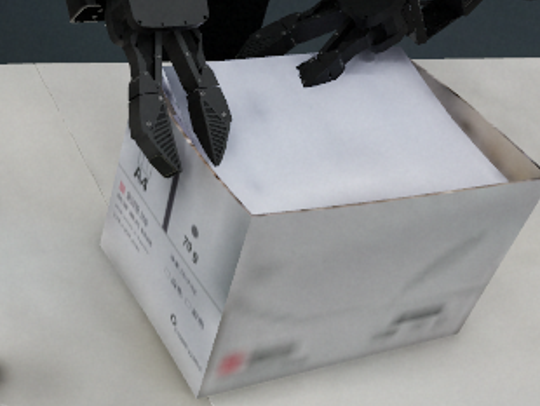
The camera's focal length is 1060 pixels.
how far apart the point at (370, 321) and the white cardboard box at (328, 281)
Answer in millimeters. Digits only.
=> 106
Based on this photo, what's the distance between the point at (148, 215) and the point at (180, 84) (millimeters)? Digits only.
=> 133
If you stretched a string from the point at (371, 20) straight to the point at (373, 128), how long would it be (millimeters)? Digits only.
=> 110
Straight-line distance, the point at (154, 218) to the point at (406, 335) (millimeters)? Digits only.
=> 297
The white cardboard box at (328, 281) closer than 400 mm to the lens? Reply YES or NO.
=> NO
